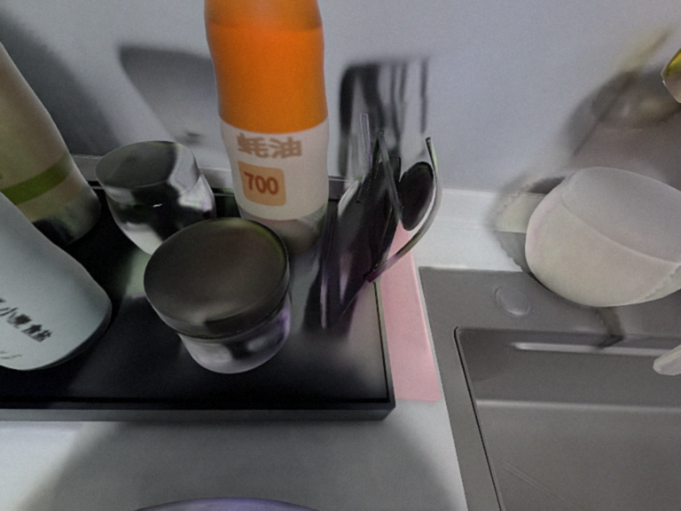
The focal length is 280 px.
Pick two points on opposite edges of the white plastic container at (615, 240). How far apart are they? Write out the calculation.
True size ≈ 13.1 cm
Edges: (602, 166), (602, 306)
Size in pixels = 306 - 166 = 140 px
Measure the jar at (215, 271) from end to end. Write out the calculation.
True size ≈ 9.9 cm
Edges: (181, 229), (279, 349)
Size in pixels = sqrt((279 - 181)^2 + (349 - 229)^2) = 155 px
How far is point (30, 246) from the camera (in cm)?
14.6
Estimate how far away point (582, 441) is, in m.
0.388
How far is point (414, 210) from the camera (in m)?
0.224
